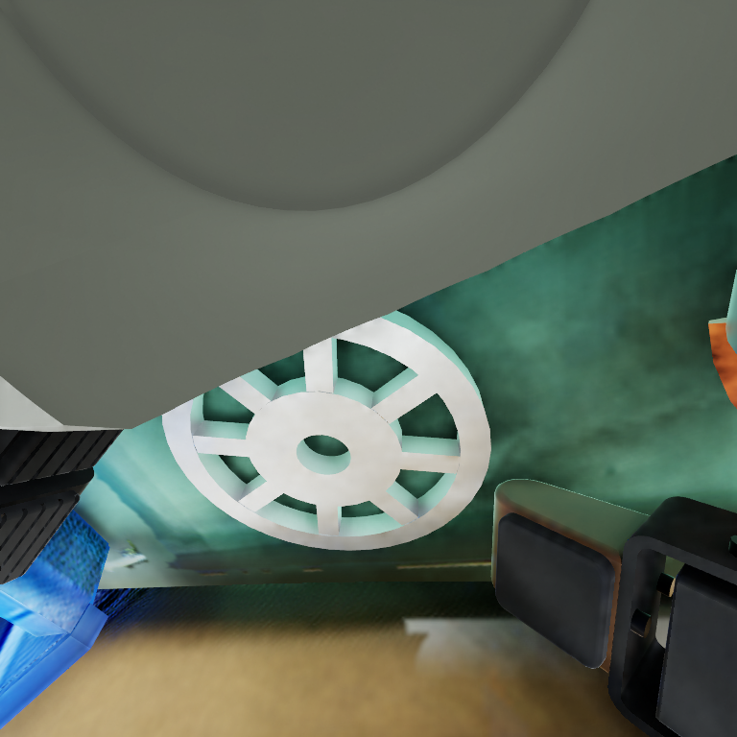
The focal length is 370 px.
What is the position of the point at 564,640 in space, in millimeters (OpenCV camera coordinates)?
(37, 51, 69)

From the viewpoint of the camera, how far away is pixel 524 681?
8.3 cm

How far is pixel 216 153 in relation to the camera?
2.31 inches

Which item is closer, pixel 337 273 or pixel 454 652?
pixel 337 273

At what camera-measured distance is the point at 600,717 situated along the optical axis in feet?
0.249

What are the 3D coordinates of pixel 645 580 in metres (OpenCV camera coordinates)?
(0.049, 0.038, 0.066)

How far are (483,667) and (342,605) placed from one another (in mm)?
40

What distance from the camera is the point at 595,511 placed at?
0.076 meters

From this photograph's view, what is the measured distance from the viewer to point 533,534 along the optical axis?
0.236 ft

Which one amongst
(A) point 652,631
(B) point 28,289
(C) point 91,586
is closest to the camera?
(B) point 28,289

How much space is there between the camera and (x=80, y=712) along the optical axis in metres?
0.100

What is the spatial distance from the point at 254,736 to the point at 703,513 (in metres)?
0.108

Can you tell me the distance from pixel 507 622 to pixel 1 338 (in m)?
0.113

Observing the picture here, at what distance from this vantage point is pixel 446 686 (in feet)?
0.282

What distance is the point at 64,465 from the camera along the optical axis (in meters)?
0.064

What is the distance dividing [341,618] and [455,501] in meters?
0.050
